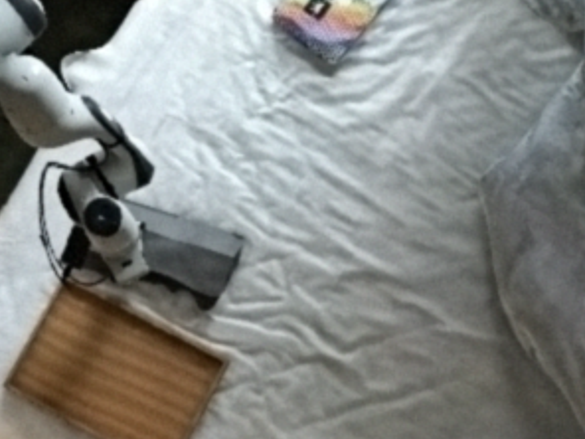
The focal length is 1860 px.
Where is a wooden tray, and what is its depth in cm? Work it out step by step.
Position in the image: (93, 368)
Opposite edges: (39, 332), (195, 416)
Apparent size = √((195 - 39)² + (416 - 332)²) = 177 px
Actual size ≈ 34.9 cm
Distance from the camera = focal length × actual size / apparent size = 1860 × 34.9 / 177 = 366.7 cm
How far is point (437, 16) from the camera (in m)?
3.808
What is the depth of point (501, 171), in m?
3.619
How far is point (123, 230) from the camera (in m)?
3.329
